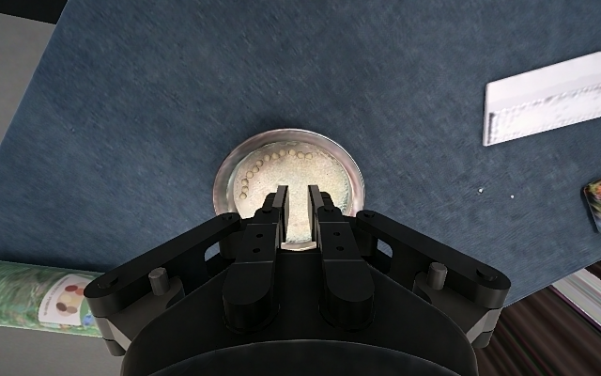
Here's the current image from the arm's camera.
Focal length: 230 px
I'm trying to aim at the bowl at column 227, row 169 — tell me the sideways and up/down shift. Left 2.3 inches; up 0.4 inches
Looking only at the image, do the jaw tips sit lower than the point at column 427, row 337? No
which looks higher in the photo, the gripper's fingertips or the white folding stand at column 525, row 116 The white folding stand at column 525, row 116
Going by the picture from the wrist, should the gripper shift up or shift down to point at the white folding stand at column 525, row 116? Up
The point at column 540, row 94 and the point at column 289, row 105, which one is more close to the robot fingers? The point at column 289, row 105
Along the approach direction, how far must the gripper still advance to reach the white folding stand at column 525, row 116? Around 3.1 inches
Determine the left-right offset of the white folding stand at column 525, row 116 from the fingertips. Right 8.3 inches
